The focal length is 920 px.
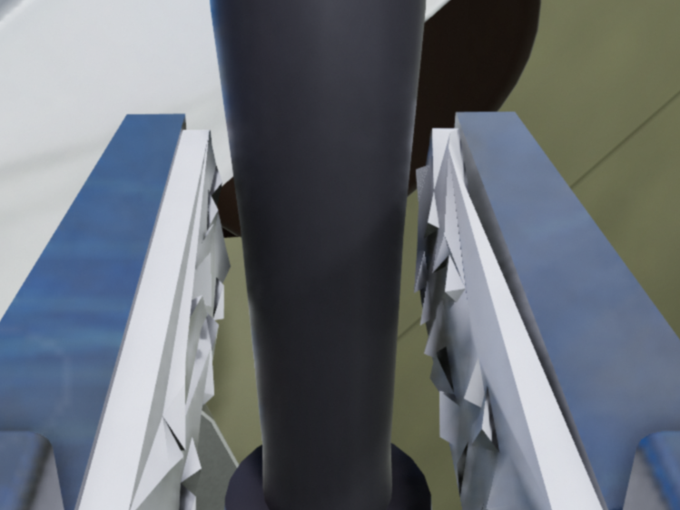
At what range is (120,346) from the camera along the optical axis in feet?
0.143

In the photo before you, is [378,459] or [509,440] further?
[378,459]

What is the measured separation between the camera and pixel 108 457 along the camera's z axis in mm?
38

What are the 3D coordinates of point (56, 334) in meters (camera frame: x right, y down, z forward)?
(-0.014, 0.004, 0.044)

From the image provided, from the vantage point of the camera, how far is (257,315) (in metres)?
0.068

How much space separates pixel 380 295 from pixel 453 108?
563 mm

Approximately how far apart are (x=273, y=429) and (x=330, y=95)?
2.9 centimetres

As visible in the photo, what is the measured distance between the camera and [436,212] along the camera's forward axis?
0.207 ft

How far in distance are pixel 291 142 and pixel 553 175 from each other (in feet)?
0.056

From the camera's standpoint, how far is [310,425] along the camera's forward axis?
0.230 ft

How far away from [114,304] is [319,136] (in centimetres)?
1.7

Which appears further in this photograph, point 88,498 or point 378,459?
point 378,459

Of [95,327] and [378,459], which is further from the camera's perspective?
[378,459]

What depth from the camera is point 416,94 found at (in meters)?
0.060

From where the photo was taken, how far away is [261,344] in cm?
6.9

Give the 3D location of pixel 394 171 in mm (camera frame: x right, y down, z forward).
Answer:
(4, -6, 61)

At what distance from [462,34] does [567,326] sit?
0.565 meters

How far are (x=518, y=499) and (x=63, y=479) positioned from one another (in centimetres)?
1.9

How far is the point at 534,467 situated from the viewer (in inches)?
1.52

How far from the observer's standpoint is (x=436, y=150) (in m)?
0.066

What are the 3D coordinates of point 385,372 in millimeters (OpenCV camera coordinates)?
(3, 9, 70)
